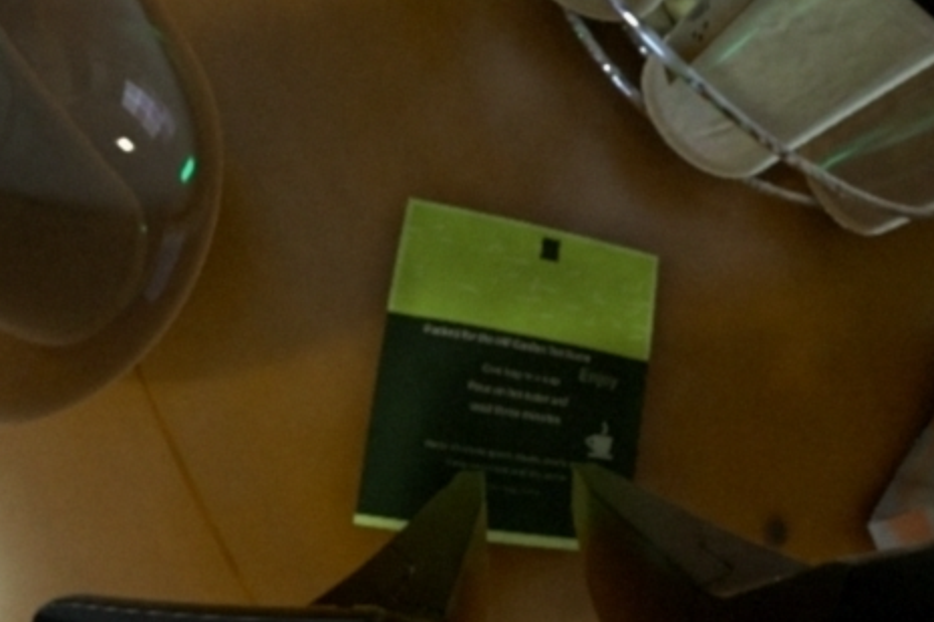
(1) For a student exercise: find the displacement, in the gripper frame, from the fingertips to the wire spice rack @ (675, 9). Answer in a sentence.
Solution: 5.3 cm right, 11.3 cm up and 8.4 cm forward to get there.
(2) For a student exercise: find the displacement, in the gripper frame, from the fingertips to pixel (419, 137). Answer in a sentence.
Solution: 2.2 cm left, 6.7 cm up and 5.8 cm forward to get there.
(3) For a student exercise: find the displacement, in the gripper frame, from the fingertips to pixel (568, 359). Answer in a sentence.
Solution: 1.3 cm right, 1.5 cm up and 3.7 cm forward to get there.
